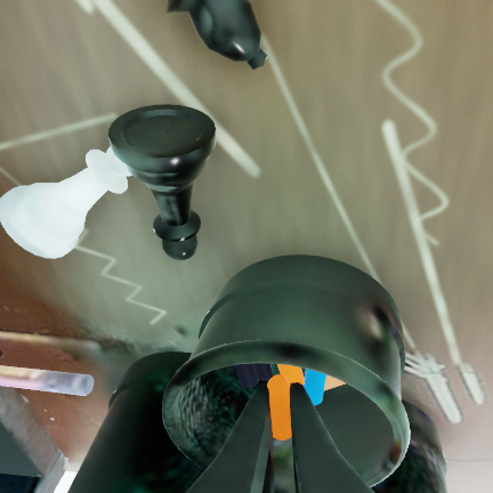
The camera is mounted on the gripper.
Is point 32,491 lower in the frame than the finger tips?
yes
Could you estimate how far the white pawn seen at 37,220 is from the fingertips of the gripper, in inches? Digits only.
3.0
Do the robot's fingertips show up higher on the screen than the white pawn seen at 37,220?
no
